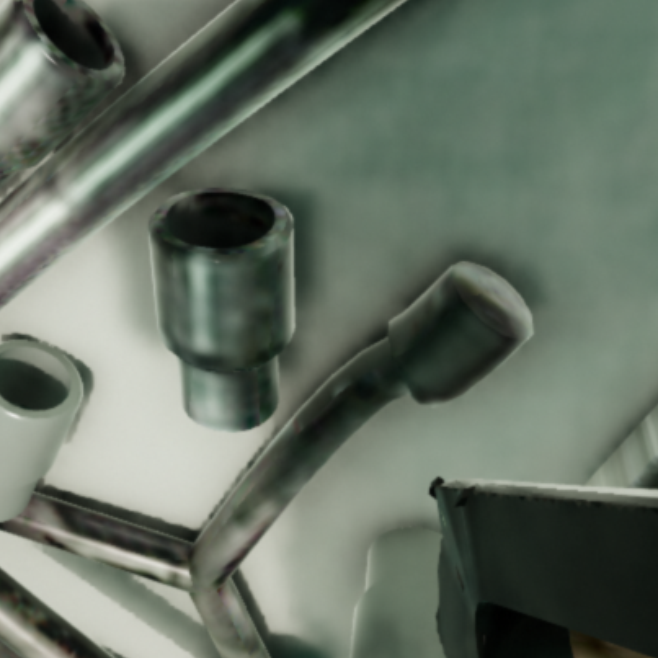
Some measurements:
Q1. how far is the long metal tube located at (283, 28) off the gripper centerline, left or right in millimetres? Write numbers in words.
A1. right by twelve millimetres

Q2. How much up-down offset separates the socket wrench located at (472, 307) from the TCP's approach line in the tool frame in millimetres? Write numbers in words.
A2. up by ten millimetres

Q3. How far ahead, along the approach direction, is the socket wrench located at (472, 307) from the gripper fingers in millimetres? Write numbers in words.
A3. sixty-four millimetres

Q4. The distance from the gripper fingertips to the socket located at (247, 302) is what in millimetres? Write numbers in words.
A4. sixty-six millimetres

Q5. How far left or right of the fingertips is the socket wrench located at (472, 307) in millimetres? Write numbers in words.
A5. right by forty-four millimetres

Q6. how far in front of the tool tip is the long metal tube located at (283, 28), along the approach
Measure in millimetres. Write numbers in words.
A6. fifty-two millimetres

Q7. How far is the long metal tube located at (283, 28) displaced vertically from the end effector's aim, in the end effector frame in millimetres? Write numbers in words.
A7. up by fifty-three millimetres

